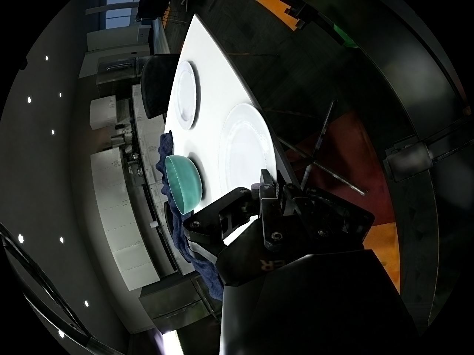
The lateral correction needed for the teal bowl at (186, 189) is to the left.
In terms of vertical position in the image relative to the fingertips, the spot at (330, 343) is further down.
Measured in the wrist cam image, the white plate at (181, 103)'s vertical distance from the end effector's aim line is 3.2 inches up.
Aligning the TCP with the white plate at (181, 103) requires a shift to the left.
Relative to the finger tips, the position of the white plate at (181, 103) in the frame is higher.
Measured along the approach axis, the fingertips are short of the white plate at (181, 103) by 12.6 inches.
